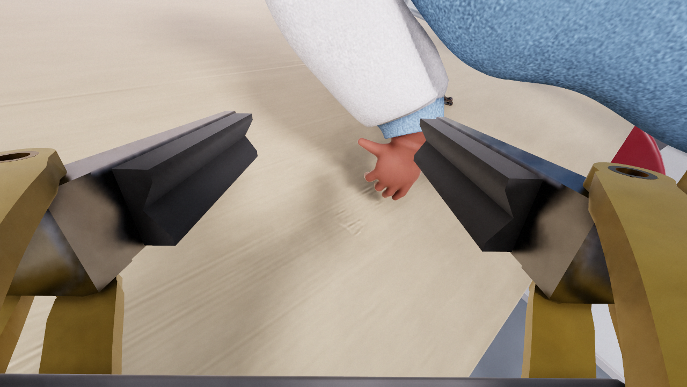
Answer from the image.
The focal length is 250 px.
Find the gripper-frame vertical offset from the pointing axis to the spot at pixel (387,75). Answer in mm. Move the gripper 25 mm up.
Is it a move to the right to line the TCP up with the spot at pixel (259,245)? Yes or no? no
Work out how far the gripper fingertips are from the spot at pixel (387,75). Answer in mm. Distance is 49 mm.
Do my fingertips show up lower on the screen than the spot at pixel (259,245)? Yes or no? No.
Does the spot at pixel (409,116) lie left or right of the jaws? Right, that's it.
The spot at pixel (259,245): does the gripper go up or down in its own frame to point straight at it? It's down.
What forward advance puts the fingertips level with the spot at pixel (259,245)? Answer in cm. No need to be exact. 2 cm.
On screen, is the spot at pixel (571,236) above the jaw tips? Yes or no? No.
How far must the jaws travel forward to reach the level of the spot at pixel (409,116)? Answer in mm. About 41 mm, forward only.
